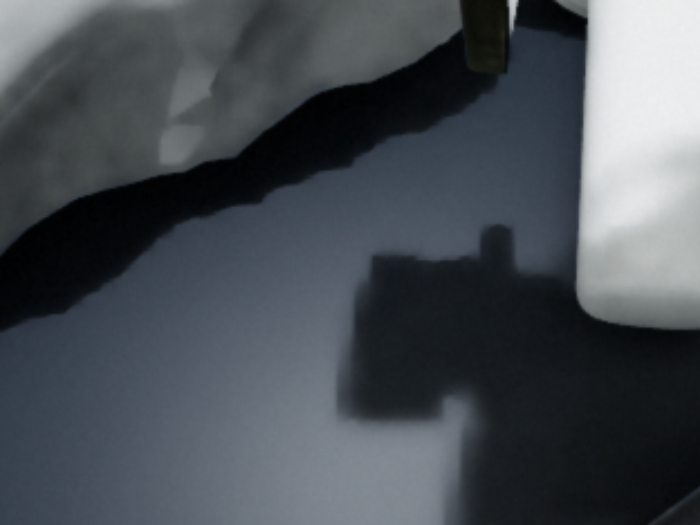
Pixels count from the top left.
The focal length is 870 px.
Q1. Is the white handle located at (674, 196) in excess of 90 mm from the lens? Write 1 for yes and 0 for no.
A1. 1

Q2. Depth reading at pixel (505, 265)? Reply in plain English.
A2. Pixel (505, 265) appears at a camera distance of 229 mm.

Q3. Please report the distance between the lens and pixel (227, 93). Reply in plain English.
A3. The z-distance from the camera to pixel (227, 93) is 211 mm.

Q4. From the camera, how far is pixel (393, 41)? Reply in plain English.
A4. Pixel (393, 41) lies at roughly 221 mm from the camera.

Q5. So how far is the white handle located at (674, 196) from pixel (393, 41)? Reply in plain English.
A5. The distance separating the white handle located at (674, 196) and pixel (393, 41) is roughly 79 mm.

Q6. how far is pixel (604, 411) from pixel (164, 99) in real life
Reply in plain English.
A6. As the crow flies, pixel (164, 99) to pixel (604, 411) is 127 mm.

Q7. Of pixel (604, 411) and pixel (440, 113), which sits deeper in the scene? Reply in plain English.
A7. Of pixel (604, 411) and pixel (440, 113), the one sitting further away is pixel (440, 113).

